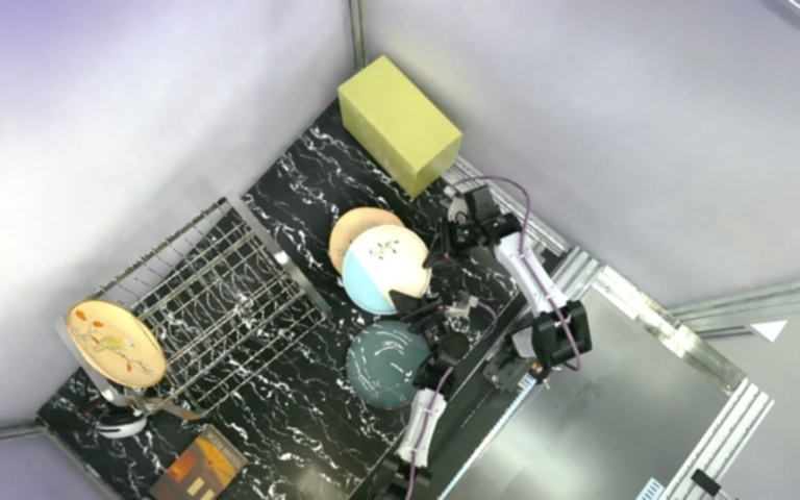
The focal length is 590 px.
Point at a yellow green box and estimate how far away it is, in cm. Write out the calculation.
Pixel: (396, 107)
Edge pixels: (353, 77), (443, 172)
Size in the image = √((443 − 353)² + (172 − 77)²) = 131 px
Real size ≈ 32.9 cm
Depth = focal length × real size ÷ size in the image = 590 × 32.9 ÷ 131 = 148.2 cm
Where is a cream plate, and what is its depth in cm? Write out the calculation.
Pixel: (136, 356)
Edge pixels: (77, 304), (156, 383)
Size in the image = √((156 − 77)² + (383 − 304)²) = 112 px
Real size ≈ 19.5 cm
Depth = focal length × real size ÷ size in the image = 590 × 19.5 ÷ 112 = 102.7 cm
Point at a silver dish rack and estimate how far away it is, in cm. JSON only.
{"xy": [291, 267], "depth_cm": 110.3}
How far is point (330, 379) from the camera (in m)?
1.447
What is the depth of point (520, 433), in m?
1.427
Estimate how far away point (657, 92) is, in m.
0.894
